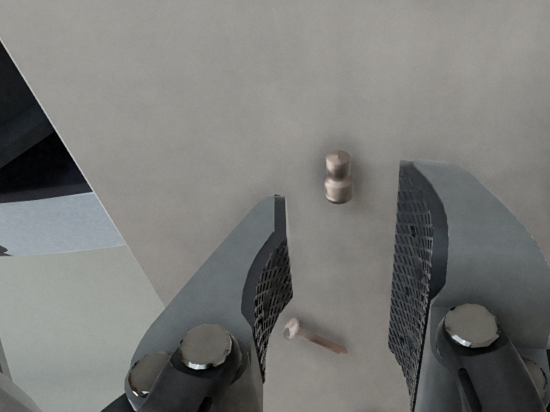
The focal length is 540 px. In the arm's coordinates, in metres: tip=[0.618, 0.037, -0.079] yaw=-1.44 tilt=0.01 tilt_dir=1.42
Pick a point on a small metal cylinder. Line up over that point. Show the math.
Small metal cylinder: pixel (337, 184)
Spot straight below the gripper: (343, 186)
Error right in the picture ≈ -0.001 m
Error up in the picture ≈ 0.000 m
Picture right, in the arm's axes = (cos(yaw), sin(yaw)) = (cos(-1.44), sin(-1.44)) = (0.130, -0.991)
Picture up, in the arm's axes = (-sin(yaw), cos(yaw)) = (0.991, 0.130)
Move = error right × picture right + error up × picture up = -0.001 × (0.130, -0.991) + 0.000 × (0.991, 0.130) = (0.000, 0.001) m
Goal = tip + move = (0.618, 0.037) + (0.000, 0.001) = (0.618, 0.038) m
Length of the move = √(0.000² + 0.001²) = 0.001 m
Lined up before moving (within 0.02 m)? 0.001 < 0.02, so yes
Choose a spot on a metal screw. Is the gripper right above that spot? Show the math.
Metal screw: pixel (292, 332)
Spot straight below the gripper: (343, 186)
Error right in the picture ≈ -0.019 m
Error up in the picture ≈ -0.070 m
Picture right, in the arm's axes = (cos(yaw), sin(yaw)) = (cos(-1.44), sin(-1.44)) = (0.130, -0.991)
Picture up, in the arm's axes = (-sin(yaw), cos(yaw)) = (0.991, 0.130)
Move = error right × picture right + error up × picture up = -0.019 × (0.130, -0.991) + (-0.070) × (0.991, 0.130) = (-0.072, 0.010) m
Goal = tip + move = (0.618, 0.037) + (-0.072, 0.010) = (0.546, 0.047) m
Length of the move = √((-0.072)² + 0.010²) = 0.073 m
Lined up (within 0.02 m)? 0.073 ≥ 0.02, so no
